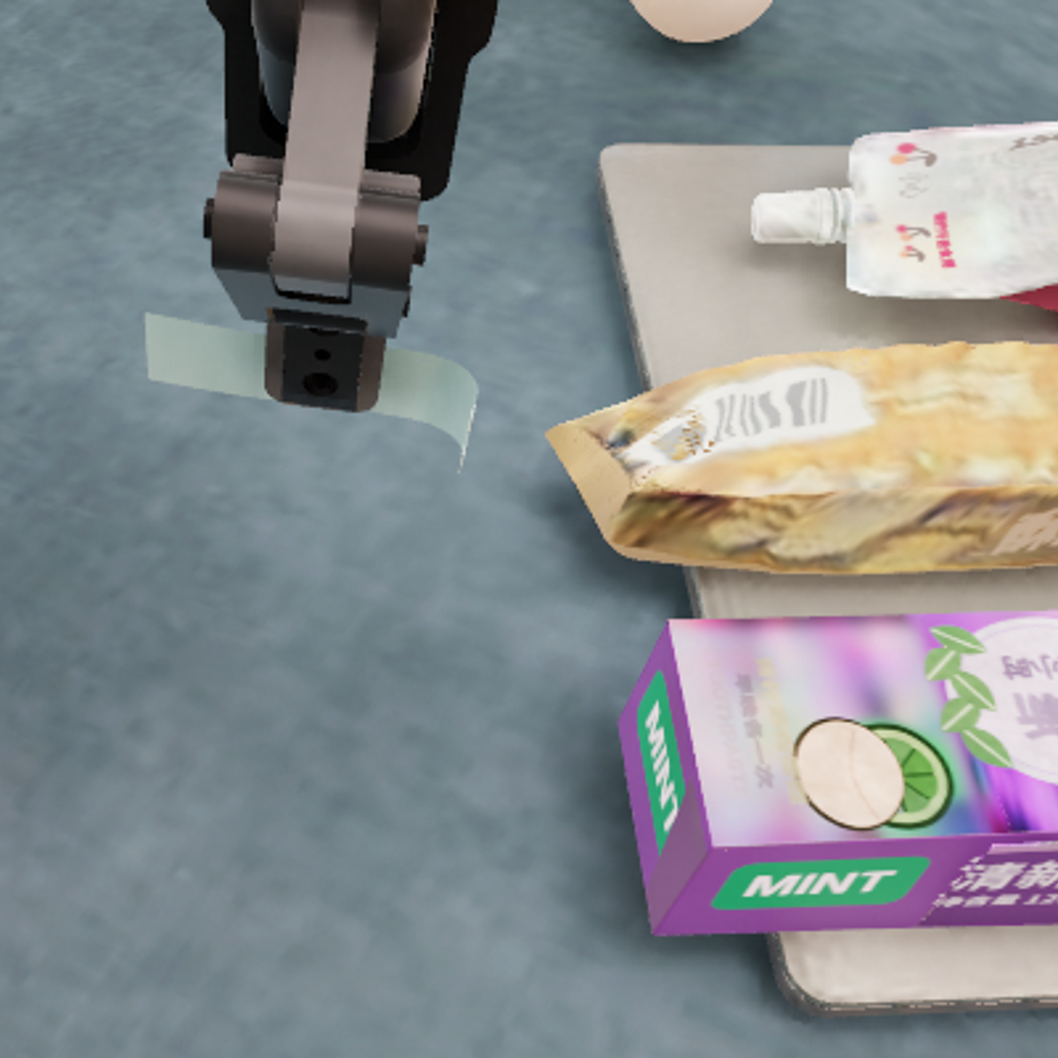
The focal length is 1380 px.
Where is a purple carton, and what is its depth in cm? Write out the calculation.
Location: (744, 802)
Edge pixels: (918, 613), (927, 928)
Size in the image = sqrt((927 - 918)^2 + (928 - 613)^2) = 315 px
Physical size ≈ 7.0 cm
Distance from the camera = focal length * physical size / size in the image = 1380 * 7.0 / 315 = 30.7 cm
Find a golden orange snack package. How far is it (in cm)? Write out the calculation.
Location: (1038, 424)
Edge pixels: (882, 349), (886, 573)
Size in the image = sqrt((886 - 882)^2 + (573 - 349)^2) = 224 px
Physical size ≈ 6.0 cm
Distance from the camera = focal length * physical size / size in the image = 1380 * 6.0 / 224 = 37.0 cm
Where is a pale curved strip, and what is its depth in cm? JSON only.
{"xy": [178, 347], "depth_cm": 27.0}
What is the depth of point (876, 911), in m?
0.305
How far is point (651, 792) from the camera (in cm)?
31.4
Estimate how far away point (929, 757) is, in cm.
29.2
